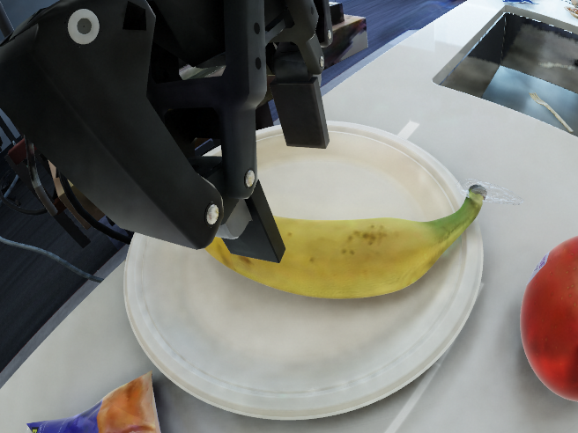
Need to know the nearer one: the cable at x=80, y=273 or the yellow banana at x=310, y=250.
I'd say the yellow banana.
Need to know the nearer one: the spot at pixel x=1, y=352 or the spot at pixel x=393, y=105.
I'd say the spot at pixel x=393, y=105.
Need to know the nearer one: the spot at pixel x=149, y=325 or the spot at pixel x=255, y=94.
I'd say the spot at pixel x=255, y=94.
Need to know the nearer one: the spot at pixel x=227, y=7 or the spot at pixel x=288, y=131.
I'd say the spot at pixel x=227, y=7.
Tell me the distance from the camera to the spot at pixel x=419, y=268. Measure in metres. No need to be exact.
Its depth is about 0.16 metres.
